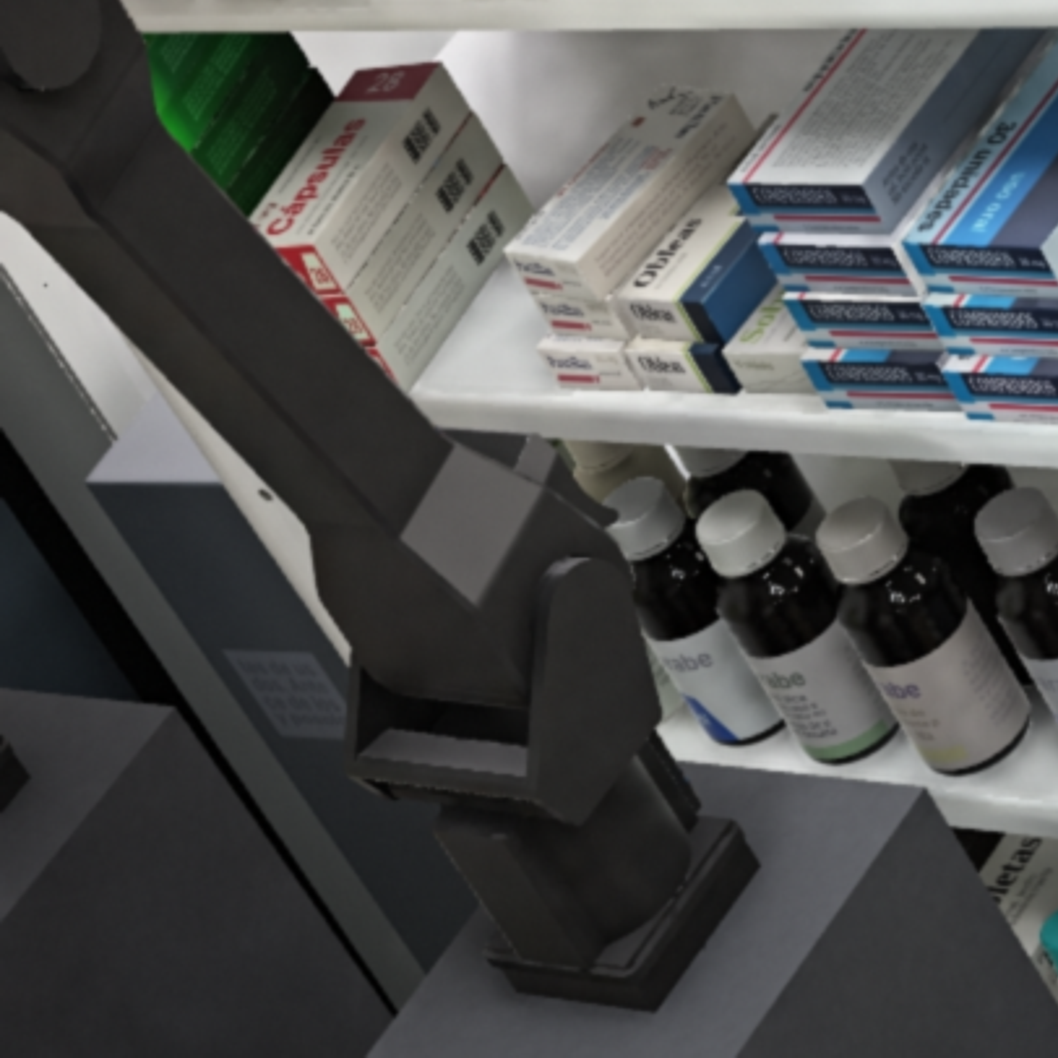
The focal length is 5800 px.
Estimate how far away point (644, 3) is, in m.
2.010
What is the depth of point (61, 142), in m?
1.538
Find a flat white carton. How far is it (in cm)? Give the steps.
Pixel: (592, 261)
Edges: (537, 292), (726, 92)
Apparent size = √((726 - 537)² + (292 - 92)²) = 275 px
Actual size ≈ 10.6 cm
Distance from the camera = focal length × actual size / apparent size = 5800 × 10.6 / 275 = 223.6 cm
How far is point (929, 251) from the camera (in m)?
2.053
